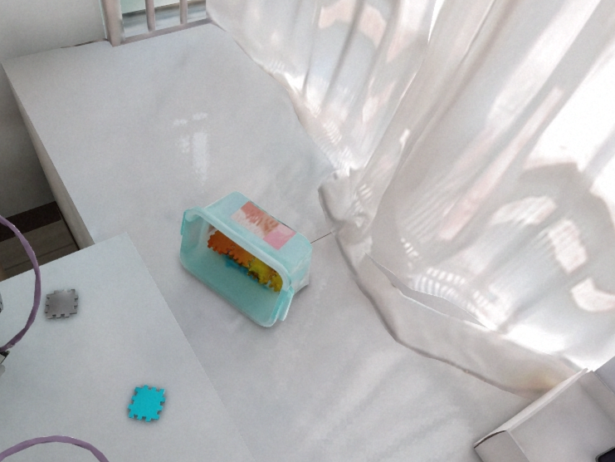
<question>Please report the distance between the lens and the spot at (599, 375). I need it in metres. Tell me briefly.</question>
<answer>0.904 metres.</answer>
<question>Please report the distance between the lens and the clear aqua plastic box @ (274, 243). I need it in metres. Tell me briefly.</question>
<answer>0.906 metres.</answer>
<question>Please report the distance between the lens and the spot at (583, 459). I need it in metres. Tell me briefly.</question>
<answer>0.859 metres.</answer>
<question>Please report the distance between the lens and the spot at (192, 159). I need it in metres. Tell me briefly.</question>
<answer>1.191 metres.</answer>
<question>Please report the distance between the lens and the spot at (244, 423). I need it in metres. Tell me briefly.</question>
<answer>0.876 metres.</answer>
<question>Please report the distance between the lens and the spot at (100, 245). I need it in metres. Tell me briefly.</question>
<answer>0.941 metres.</answer>
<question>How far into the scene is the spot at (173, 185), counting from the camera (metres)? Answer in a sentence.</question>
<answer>The depth is 1.137 metres.</answer>
